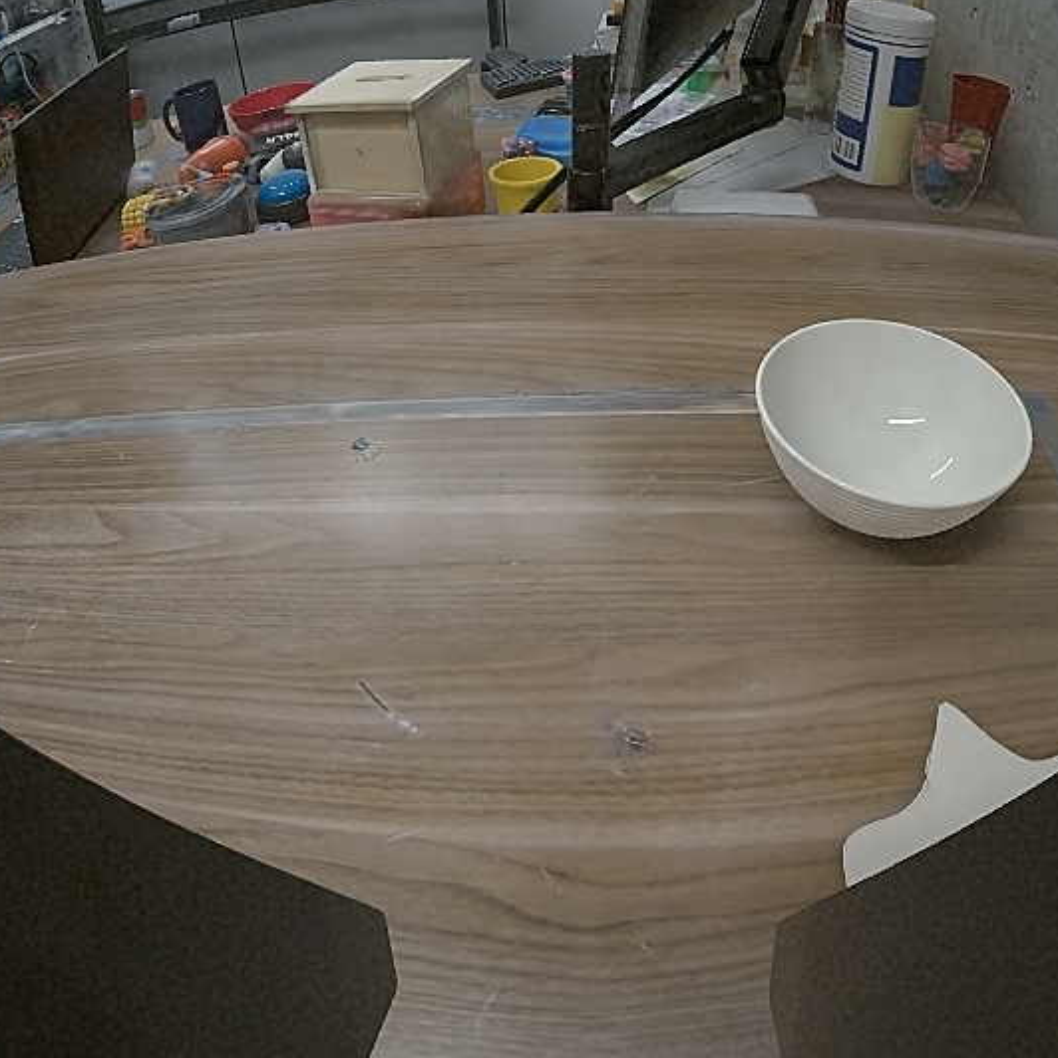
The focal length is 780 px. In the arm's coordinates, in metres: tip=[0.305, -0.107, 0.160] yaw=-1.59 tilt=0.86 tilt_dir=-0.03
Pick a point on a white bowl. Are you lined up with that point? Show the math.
White bowl: at (907, 426)
Spot straight below the gripper: (618, 1049)
Offset right in the picture ≈ 0.159 m
Offset up in the picture ≈ 0.302 m
Picture right, in the arm's axes = (cos(yaw), sin(yaw)) = (cos(-1.59), sin(-1.59)) = (-0.019, -1.000)
Picture up, in the arm's axes = (-sin(yaw), cos(yaw)) = (1.000, -0.019)
Move = offset right × picture right + offset up × picture up = 0.159 × (-0.019, -1.000) + 0.302 × (1.000, -0.019) = (0.299, -0.165) m
New position = tip + move = (0.305, -0.107) + (0.299, -0.165) = (0.604, -0.272) m
Distance to move = √(0.299² + (-0.165)²) = 0.342 m
Lined up (within 0.02 m)? 0.342 ≥ 0.02, so no
